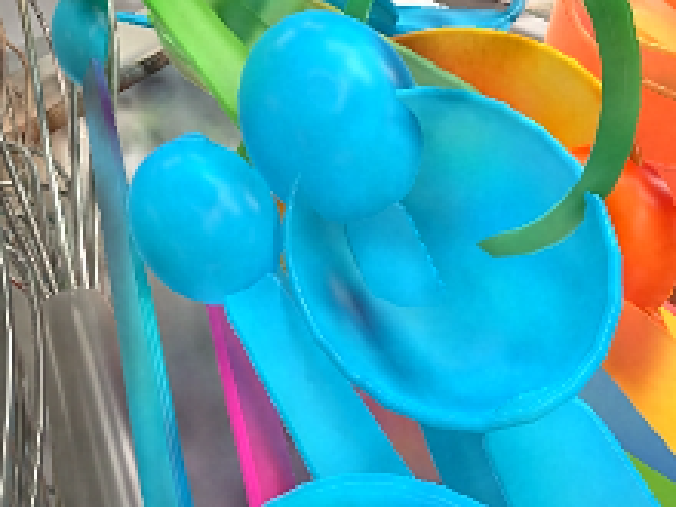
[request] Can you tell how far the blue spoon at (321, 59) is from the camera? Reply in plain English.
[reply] That's 7.4cm.
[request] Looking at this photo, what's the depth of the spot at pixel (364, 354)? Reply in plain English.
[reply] Depth: 7.3cm.
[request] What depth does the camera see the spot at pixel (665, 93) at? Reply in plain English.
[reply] 13.2cm.
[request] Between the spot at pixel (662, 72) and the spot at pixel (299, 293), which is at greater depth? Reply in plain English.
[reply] The spot at pixel (662, 72) is more distant.
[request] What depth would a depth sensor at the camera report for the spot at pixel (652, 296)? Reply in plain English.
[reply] Around 9.1cm.
